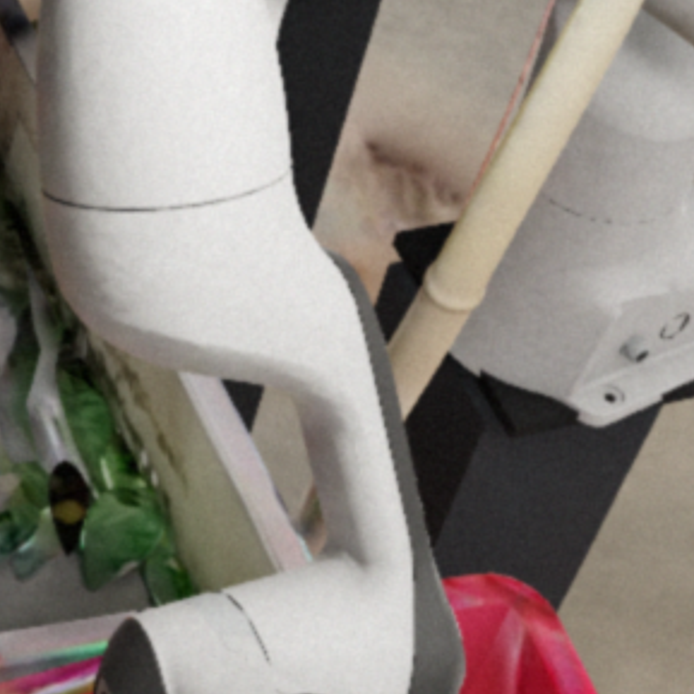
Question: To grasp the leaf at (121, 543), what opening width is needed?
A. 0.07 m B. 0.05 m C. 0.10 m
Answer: B.

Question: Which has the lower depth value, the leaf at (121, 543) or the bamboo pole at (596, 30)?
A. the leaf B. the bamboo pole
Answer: B.

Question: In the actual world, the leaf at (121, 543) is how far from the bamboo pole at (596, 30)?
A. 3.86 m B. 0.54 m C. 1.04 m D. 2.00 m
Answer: B.

